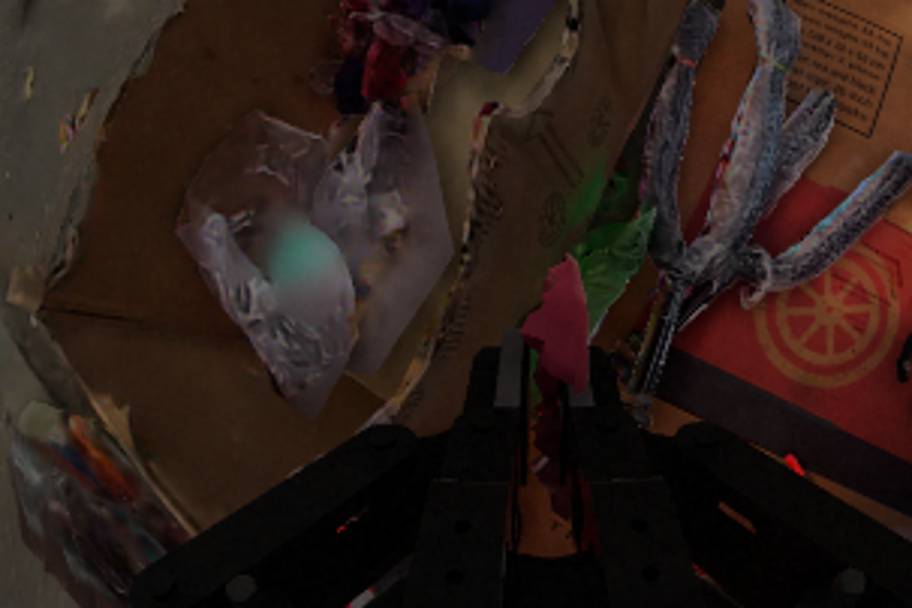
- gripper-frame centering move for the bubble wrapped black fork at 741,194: 206 millimetres right, 49 millimetres down
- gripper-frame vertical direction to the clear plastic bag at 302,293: down
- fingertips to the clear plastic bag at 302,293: 354 millimetres
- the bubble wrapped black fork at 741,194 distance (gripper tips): 443 millimetres
